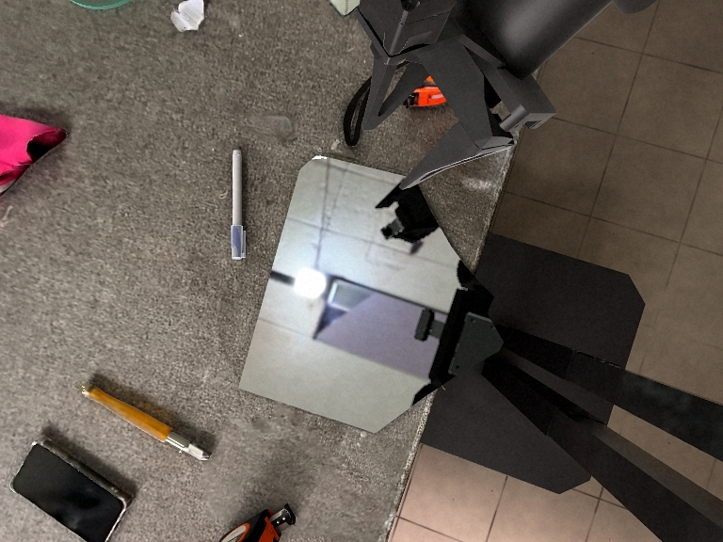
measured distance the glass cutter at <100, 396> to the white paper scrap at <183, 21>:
48.6 cm
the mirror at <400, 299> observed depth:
37.8 cm
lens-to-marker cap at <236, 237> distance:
38.7 cm
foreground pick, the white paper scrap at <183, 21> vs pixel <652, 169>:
The white paper scrap at <183, 21>
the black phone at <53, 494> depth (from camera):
39.4 cm
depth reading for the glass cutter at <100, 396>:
39.4 cm
